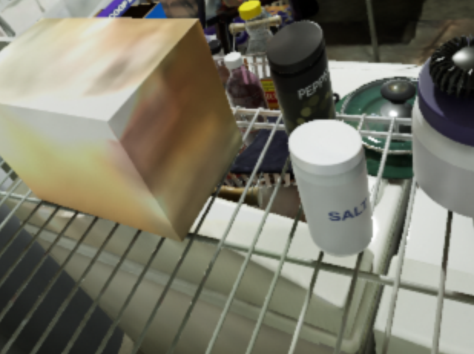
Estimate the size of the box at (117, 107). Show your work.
Physical size ≈ 22.2 cm
Edge pixels: (38, 19), (205, 205)
Size in the image = √((205 − 38)² + (205 − 19)²) = 250 px
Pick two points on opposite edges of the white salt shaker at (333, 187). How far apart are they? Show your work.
Physical size ≈ 4.0 cm
Edge pixels: (300, 196), (367, 179)
Size in the image = √((367 − 300)² + (196 − 179)²) = 69 px
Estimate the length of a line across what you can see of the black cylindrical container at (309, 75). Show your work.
Physical size ≈ 4.5 cm
Edge pixels: (273, 83), (329, 72)
Size in the image = √((329 − 273)² + (83 − 72)²) = 57 px
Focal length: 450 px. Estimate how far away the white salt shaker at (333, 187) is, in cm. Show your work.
Distance = focal length × physical size ÷ size in the image = 450 × 4.0 ÷ 69 = 26.1 cm
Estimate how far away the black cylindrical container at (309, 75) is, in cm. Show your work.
Distance = focal length × physical size ÷ size in the image = 450 × 4.5 ÷ 57 = 35.5 cm
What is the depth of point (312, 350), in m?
0.632
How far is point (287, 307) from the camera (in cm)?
57.6
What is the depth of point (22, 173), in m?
0.408
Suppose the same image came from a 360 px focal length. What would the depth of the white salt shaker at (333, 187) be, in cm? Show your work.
Distance = focal length × physical size ÷ size in the image = 360 × 4.0 ÷ 69 = 20.9 cm
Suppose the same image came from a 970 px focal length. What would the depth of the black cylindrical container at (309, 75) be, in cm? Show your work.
Distance = focal length × physical size ÷ size in the image = 970 × 4.5 ÷ 57 = 76.6 cm
